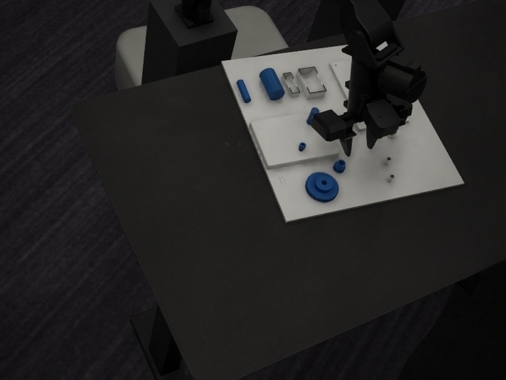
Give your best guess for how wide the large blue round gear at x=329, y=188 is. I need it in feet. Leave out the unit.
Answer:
0.2
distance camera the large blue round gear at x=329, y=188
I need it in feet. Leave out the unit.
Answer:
4.4
